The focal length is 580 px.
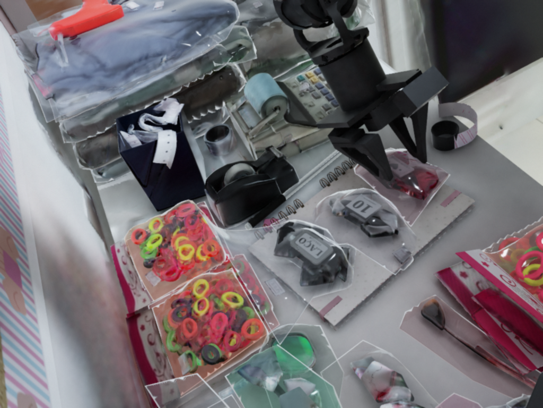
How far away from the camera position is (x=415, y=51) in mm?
1625

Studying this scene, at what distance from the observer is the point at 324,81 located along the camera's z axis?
0.817 metres

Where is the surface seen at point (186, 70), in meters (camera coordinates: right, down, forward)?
(-0.111, -0.174, 0.763)

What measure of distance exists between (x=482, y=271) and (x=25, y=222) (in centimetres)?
37.7

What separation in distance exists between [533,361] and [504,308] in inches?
1.88

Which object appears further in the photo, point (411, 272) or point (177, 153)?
point (177, 153)

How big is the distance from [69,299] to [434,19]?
135.8 centimetres

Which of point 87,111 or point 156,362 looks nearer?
point 156,362

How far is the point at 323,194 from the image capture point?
682mm

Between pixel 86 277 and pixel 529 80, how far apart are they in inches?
67.44

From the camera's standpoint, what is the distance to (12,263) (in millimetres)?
403

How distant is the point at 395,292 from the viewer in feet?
1.903

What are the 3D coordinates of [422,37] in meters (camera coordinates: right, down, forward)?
(0.417, -0.456, 1.606)

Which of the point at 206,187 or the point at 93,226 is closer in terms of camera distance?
the point at 206,187

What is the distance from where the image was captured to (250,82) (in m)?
0.747

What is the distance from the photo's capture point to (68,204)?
2.217 ft

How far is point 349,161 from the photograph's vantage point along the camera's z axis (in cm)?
71.8

